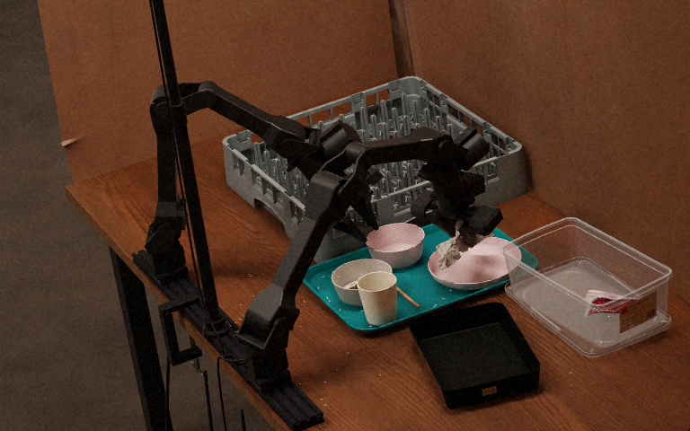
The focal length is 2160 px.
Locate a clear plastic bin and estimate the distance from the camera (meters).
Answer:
(548,258), 4.174 meters

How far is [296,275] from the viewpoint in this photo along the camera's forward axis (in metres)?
3.896

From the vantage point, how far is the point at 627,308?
390.5 centimetres

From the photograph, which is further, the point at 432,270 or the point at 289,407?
the point at 432,270

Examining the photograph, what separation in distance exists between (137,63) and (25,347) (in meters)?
1.218

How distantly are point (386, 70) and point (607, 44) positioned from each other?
114.9 cm

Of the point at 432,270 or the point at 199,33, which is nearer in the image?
the point at 432,270

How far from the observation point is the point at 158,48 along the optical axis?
3.881 m

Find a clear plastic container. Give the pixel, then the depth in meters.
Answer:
(590, 350), 3.930 meters

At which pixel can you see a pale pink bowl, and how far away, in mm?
[381,245], 4361 mm

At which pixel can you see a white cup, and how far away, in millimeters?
(375, 303), 4070 millimeters

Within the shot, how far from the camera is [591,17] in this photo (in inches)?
159.10

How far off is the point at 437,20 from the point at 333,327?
898 mm

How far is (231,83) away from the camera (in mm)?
4922

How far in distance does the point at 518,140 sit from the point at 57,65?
102.3cm

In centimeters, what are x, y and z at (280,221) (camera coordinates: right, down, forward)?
(-13.5, 1.2, 454.3)

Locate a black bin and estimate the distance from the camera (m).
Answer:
(482, 365), 3.942 m

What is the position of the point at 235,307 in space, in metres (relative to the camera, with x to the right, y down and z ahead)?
(-0.215, 0.181, 4.251)

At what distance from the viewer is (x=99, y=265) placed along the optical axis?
607.3cm

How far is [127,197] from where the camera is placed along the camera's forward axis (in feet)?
15.545

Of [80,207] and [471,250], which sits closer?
[471,250]

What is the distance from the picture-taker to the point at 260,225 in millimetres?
4541
